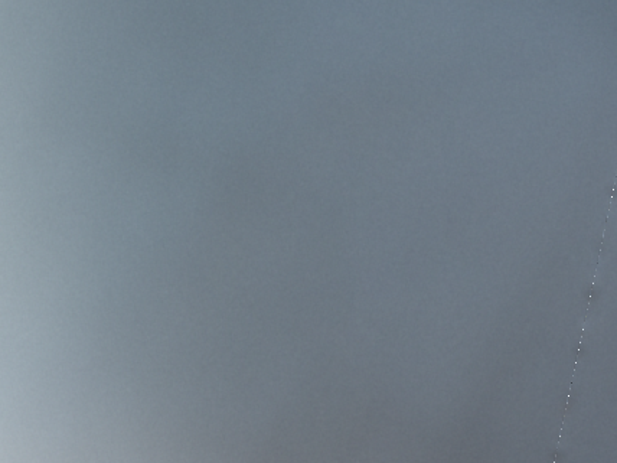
Question: The spot at pixel [33, 354]: how much farther than the spot at pixel [297, 165], in cm? Say it as you would aloud.
Answer: twenty-six centimetres

Question: please estimate depth for the spot at pixel [613, 209]
(Unit: cm) Say it as you would aloud.
Answer: fifty centimetres

Question: How far away from the viewer does the spot at pixel [440, 380] sit, in cm? Say it as you would aloud.
Answer: fifty-nine centimetres

Question: How far away does the spot at pixel [362, 289] sit from the point where this was shot, in cm? Say it as you would aloud.
Answer: sixty-two centimetres

